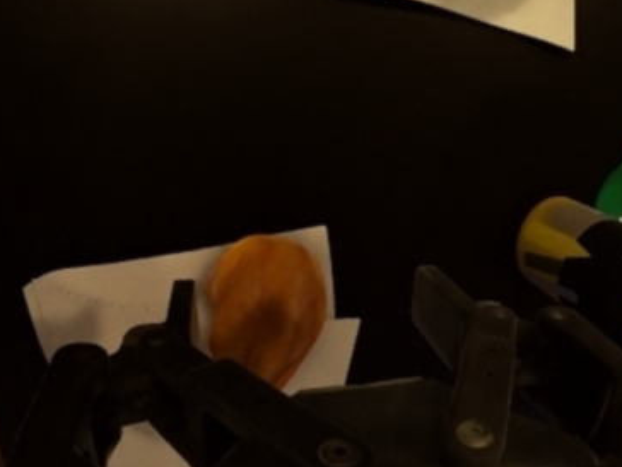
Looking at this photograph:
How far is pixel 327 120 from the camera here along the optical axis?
22.7 centimetres

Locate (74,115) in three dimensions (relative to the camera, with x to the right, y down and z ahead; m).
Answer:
(-0.116, -0.059, 0.204)

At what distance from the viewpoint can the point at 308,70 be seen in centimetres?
21.8

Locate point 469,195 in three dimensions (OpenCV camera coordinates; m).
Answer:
(0.090, -0.021, 0.253)

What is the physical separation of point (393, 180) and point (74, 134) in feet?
0.549

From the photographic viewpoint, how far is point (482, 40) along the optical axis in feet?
0.746

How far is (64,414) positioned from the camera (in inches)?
3.03

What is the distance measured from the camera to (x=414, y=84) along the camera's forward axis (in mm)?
229

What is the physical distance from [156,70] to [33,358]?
18.7 centimetres

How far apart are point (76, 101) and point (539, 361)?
0.739 ft

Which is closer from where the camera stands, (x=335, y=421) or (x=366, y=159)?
(x=335, y=421)

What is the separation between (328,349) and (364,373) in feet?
0.118

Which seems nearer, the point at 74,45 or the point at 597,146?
the point at 74,45

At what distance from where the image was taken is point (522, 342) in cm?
12.2

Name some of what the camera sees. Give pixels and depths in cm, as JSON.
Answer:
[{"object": "orange-brown flat food", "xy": [258, 303], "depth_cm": 23.1}, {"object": "yellow drink can", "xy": [616, 264], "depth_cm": 18.2}]

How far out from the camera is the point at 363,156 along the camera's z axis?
9.29 inches

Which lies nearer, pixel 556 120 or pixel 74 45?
pixel 74 45

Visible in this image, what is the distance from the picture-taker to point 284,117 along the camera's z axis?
22.3 centimetres
